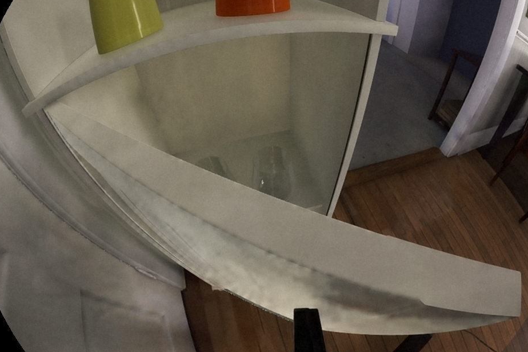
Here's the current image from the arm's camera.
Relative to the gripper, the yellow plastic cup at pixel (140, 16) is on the left.
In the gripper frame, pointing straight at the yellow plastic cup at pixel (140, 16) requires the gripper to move up.
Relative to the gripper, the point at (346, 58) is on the right.
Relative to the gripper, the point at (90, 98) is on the left.
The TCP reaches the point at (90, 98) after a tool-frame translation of 28.0 cm left, 15.1 cm up and 14.3 cm forward.
